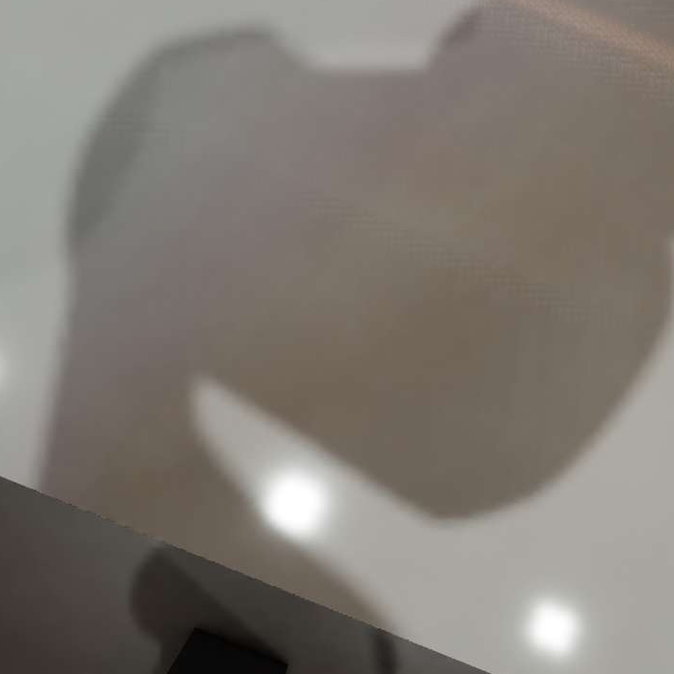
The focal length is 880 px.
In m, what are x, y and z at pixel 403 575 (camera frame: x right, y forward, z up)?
(0.026, 0.347, -0.095)

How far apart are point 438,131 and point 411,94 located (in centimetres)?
1.7

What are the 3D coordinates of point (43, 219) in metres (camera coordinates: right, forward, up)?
(-0.113, 0.350, 0.045)

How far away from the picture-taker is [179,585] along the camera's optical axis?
1220 mm

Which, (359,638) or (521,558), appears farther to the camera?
(359,638)

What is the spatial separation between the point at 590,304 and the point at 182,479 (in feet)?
0.571

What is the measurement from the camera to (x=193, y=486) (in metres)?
0.351

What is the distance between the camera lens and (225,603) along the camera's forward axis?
3.992ft

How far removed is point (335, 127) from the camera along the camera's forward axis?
0.340 m

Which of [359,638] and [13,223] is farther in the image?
[359,638]

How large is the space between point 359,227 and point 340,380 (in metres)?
0.060

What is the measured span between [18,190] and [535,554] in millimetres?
247

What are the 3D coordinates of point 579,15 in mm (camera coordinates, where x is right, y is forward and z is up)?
(91, 332, 120)

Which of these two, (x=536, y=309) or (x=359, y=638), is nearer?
(x=536, y=309)

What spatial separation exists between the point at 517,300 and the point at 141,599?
102.2 centimetres

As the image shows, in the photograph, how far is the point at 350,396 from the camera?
1.132ft

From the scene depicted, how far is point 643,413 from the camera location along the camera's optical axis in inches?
13.28

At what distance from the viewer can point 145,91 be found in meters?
0.344

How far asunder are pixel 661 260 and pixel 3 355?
0.259 metres

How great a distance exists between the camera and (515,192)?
1.105 ft

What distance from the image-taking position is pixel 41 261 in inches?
13.80
